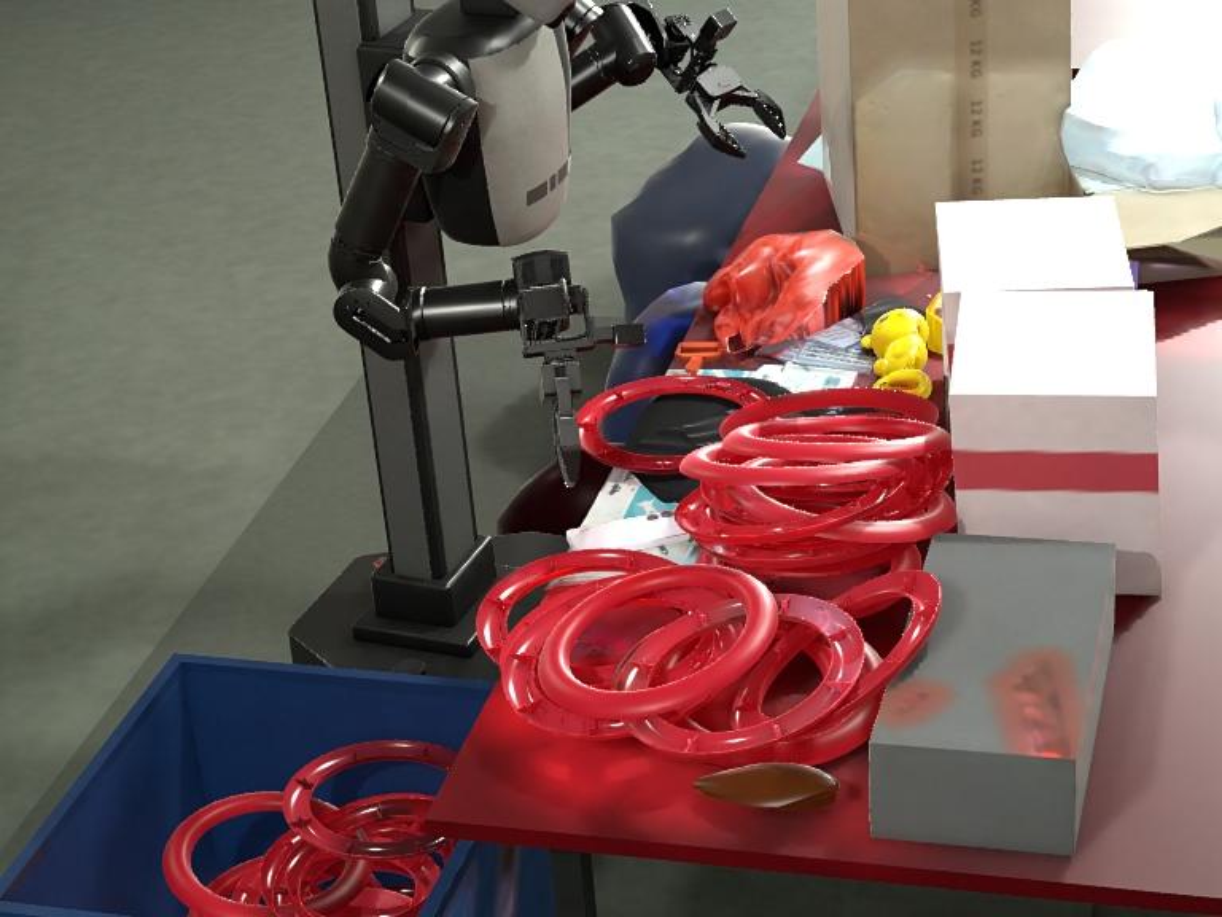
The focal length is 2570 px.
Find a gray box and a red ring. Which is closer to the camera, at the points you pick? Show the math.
Gray box: at (977, 760), depth ≈ 286.9 cm
Red ring: at (745, 438), depth ≈ 337.1 cm
Compare the depths: 286.9 < 337.1
Closer to the camera: gray box
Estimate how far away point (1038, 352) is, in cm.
336.8
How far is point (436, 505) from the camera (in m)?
4.16
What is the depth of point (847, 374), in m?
4.00
